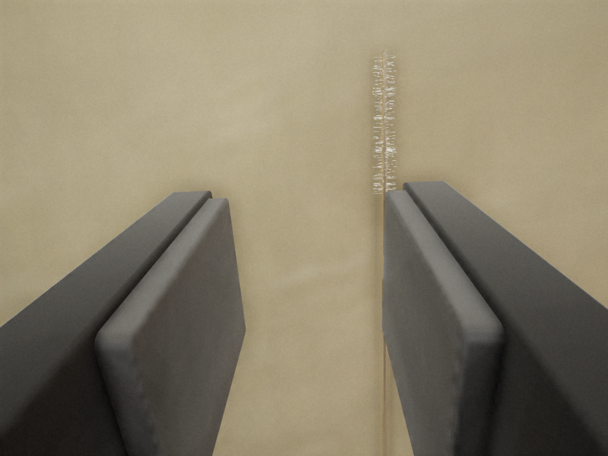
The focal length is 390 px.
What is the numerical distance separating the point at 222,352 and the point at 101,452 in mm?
26

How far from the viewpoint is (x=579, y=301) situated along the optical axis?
0.03m

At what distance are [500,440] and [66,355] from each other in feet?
0.11

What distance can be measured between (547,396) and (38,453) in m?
0.03

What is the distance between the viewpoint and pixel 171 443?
3.7 centimetres

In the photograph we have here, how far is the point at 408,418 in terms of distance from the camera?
50mm

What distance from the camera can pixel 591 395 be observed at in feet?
0.07

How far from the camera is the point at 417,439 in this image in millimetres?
46

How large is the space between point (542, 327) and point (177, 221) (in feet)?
0.14

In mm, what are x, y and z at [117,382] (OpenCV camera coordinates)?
(-15, 13, 32)

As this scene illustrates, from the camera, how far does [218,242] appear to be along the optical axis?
0.06m

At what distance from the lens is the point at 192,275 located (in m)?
0.04

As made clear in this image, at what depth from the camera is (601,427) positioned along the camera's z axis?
2.0 cm

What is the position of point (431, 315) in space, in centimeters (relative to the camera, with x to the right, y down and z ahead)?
(1.2, 0.8, 3.8)
